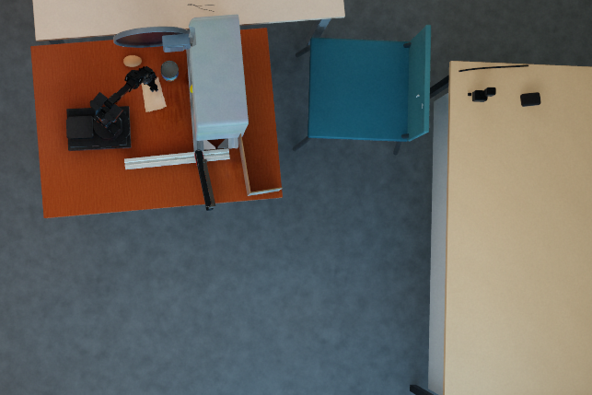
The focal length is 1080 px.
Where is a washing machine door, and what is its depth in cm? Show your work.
Location: (164, 38)
Endpoints: (113, 39), (190, 39)
Span in pixels = 190 − 113 = 77 px
Physical span ≈ 27.7 cm
Distance from the camera = focal length × physical span / span in pixels = 1080 × 27.7 / 77 = 388.5 cm
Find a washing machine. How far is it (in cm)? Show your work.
Location: (208, 69)
Endpoints: (190, 79), (243, 75)
Span in pixels = √((243 − 190)² + (79 − 75)²) = 53 px
Physical span ≈ 18.3 cm
Distance from the camera = focal length × physical span / span in pixels = 1080 × 18.3 / 53 = 372.9 cm
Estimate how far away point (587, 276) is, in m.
4.192
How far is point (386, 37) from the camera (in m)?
4.978
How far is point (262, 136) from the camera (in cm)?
416.5
